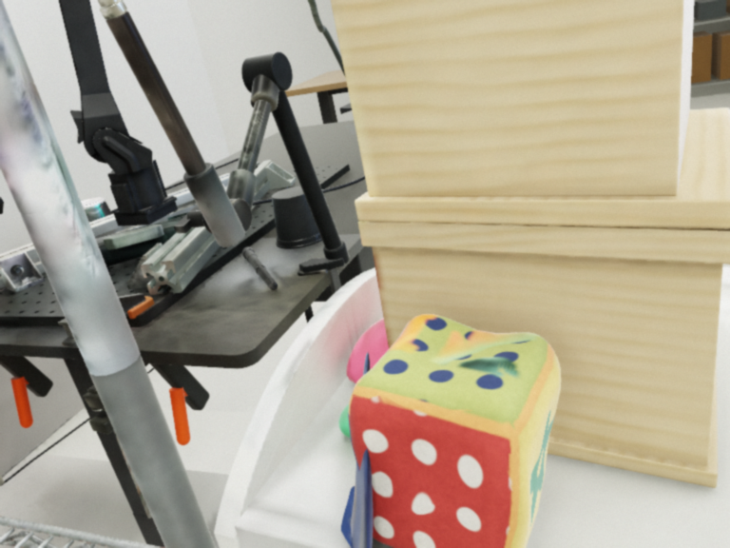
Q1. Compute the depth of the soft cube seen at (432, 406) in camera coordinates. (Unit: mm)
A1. 168 millimetres

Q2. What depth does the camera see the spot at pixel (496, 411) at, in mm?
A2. 162 millimetres

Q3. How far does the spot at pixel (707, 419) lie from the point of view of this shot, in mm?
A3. 210 millimetres

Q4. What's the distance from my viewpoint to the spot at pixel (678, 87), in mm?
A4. 172 millimetres

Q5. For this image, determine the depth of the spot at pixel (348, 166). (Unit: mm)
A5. 1146 millimetres

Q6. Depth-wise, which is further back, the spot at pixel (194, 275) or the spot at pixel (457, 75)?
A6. the spot at pixel (194, 275)

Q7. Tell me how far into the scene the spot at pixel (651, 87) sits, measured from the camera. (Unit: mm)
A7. 175 millimetres

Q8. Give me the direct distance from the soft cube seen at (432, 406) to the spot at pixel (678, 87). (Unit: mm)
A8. 114 millimetres

